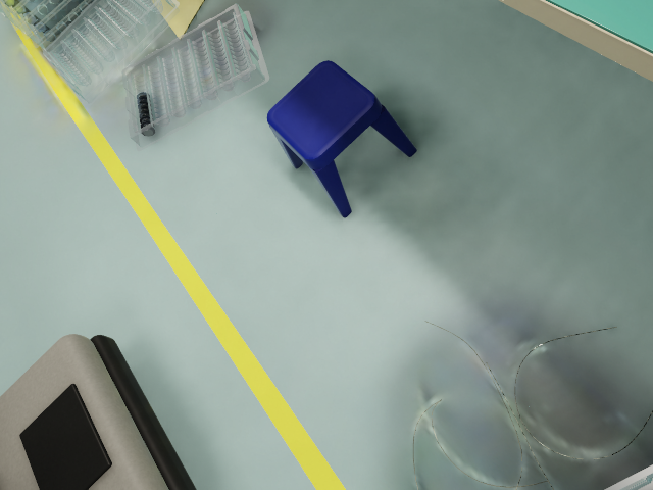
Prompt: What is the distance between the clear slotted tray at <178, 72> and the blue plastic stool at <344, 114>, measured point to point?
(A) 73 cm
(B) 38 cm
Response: A

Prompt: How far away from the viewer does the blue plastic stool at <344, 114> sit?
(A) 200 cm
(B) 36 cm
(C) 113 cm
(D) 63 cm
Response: C

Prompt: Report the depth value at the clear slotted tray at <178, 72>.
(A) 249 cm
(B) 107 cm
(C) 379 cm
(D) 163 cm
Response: D

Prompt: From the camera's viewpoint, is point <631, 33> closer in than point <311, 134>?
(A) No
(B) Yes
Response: B

